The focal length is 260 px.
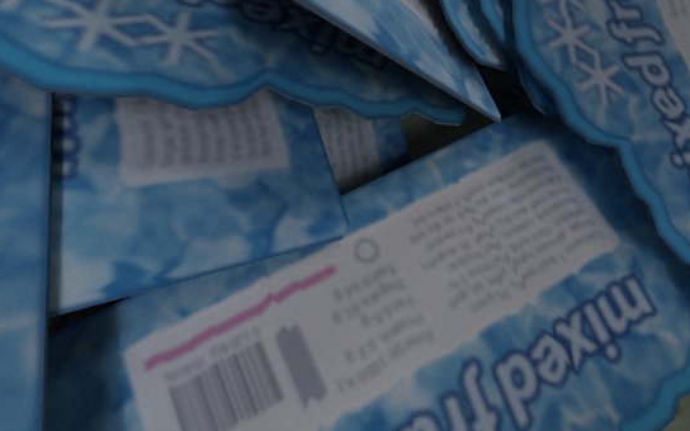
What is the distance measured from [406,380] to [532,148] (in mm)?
64

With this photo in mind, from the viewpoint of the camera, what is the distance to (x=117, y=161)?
0.155 ft

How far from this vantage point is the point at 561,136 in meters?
0.07

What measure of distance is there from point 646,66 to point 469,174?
4.7cm

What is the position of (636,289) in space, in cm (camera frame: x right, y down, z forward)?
(6.6, 1.7, 6.2)

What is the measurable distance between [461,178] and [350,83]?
0.04 metres

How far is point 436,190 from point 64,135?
0.07 m

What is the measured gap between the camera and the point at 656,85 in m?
0.06

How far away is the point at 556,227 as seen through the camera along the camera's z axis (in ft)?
0.21

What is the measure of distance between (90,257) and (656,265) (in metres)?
0.12

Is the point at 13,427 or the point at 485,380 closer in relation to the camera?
the point at 13,427

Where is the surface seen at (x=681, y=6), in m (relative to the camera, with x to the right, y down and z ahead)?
(0.086, -0.053, 0.067)

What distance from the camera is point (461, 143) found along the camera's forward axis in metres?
0.07

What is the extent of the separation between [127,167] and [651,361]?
4.44 inches

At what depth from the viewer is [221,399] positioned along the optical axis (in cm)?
5.1

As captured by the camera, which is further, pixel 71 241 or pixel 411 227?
pixel 411 227

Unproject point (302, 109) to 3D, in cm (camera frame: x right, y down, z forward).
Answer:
(-1.1, -2.7, 6.5)

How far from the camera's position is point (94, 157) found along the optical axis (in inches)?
1.82

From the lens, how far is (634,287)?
63mm

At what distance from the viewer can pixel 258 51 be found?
0.05 metres
